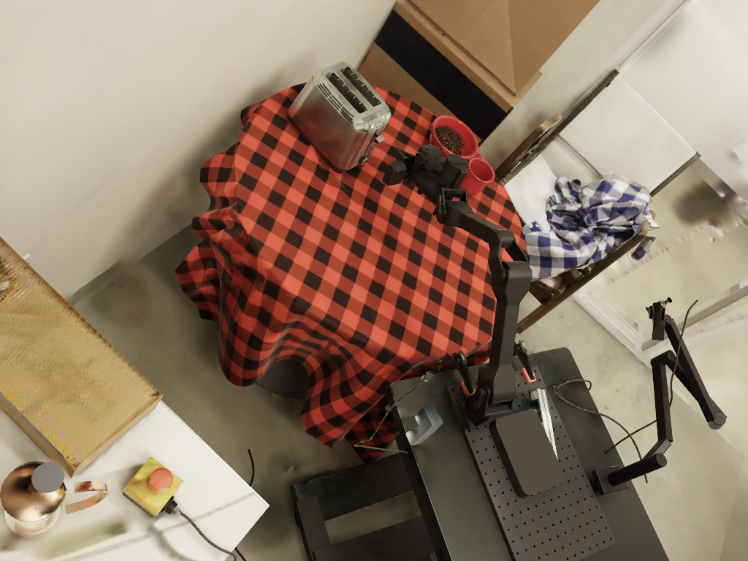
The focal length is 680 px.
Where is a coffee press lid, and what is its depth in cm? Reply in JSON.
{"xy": [35, 486], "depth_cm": 97.9}
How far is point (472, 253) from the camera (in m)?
1.940
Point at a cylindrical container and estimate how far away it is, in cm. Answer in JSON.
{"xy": [42, 527], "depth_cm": 107.4}
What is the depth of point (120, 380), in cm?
123.6
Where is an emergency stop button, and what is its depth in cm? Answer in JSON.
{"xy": [156, 490], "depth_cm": 115.5}
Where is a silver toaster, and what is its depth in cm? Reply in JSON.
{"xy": [343, 143], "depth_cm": 176.9}
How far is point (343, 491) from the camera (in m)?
2.122
